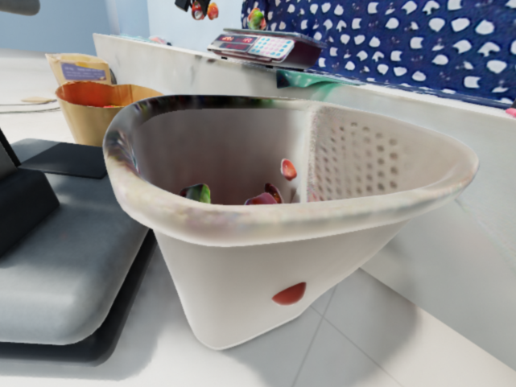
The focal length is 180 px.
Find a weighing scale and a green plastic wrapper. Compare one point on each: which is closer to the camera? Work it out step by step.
Weighing scale: at (302, 39), depth ≈ 57.0 cm
Green plastic wrapper: at (282, 75), depth ≈ 51.5 cm
Depths: 51.5 < 57.0
Answer: green plastic wrapper
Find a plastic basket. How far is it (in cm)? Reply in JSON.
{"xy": [249, 248], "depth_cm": 13.6}
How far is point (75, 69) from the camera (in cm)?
116.1
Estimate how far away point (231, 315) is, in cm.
23.7
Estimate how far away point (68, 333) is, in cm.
23.5
